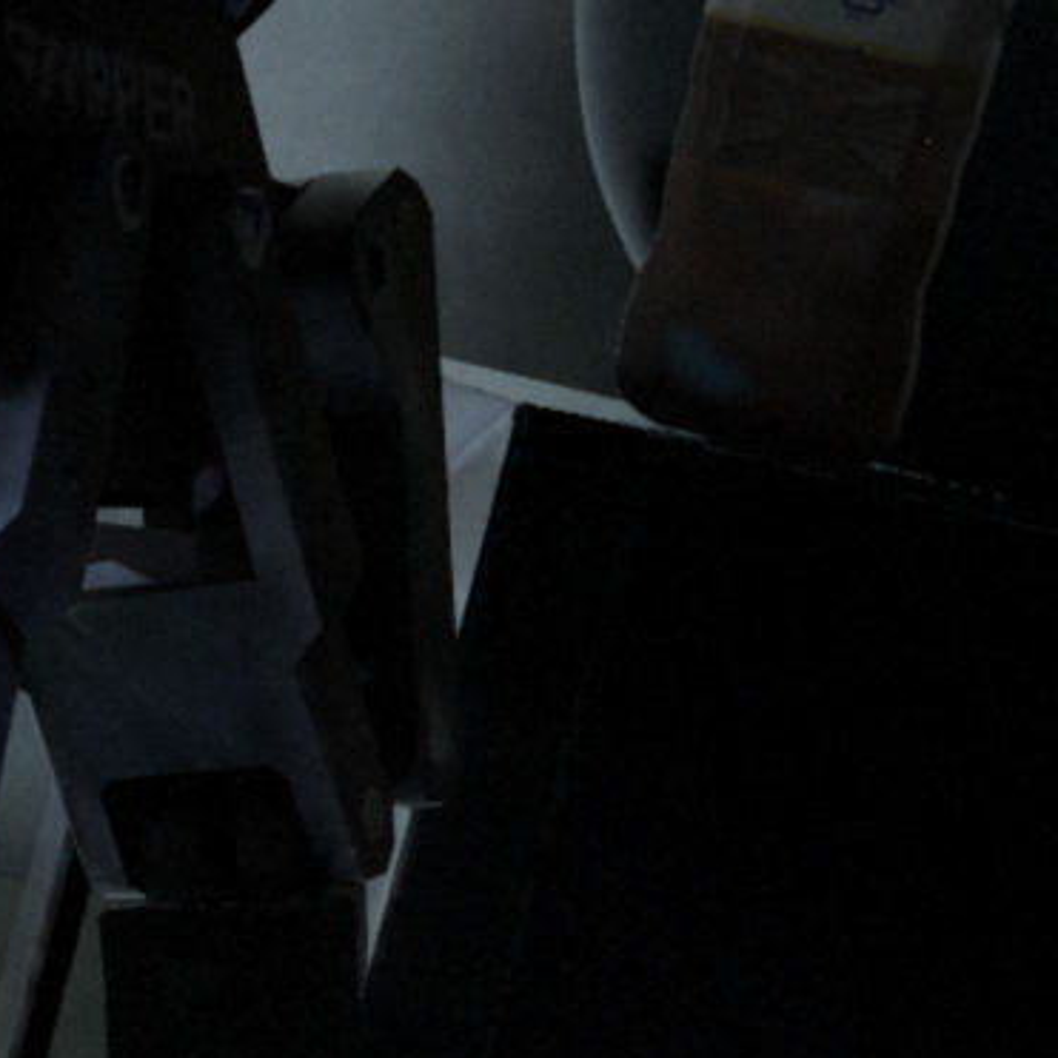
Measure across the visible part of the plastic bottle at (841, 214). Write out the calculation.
True size ~ 5.7 cm
Edge pixels: (667, 169), (943, 241)
Size in the image = sqrt((943 - 667)**2 + (241 - 169)**2) = 285 px
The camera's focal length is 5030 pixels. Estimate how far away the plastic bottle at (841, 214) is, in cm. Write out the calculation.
Distance = focal length * true size / size in the image = 5030 * 5.7 / 285 = 100.6 cm
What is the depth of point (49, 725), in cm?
44.3
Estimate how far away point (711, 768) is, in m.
0.967
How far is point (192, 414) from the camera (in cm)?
43.2
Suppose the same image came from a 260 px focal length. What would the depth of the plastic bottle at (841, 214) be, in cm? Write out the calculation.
Distance = focal length * true size / size in the image = 260 * 5.7 / 285 = 5.2 cm
